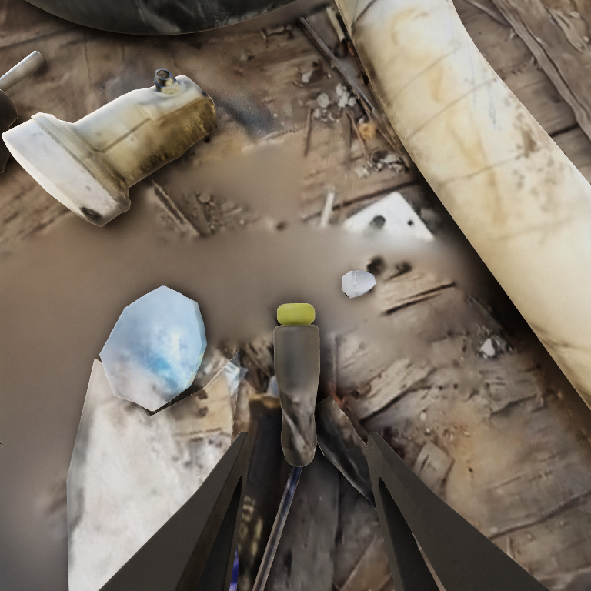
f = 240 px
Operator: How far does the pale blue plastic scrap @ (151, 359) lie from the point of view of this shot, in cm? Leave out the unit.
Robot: 15.1
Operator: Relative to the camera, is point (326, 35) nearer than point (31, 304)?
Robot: no
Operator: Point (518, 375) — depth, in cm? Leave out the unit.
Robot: 16.5
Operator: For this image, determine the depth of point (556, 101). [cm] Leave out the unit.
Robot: 20.1
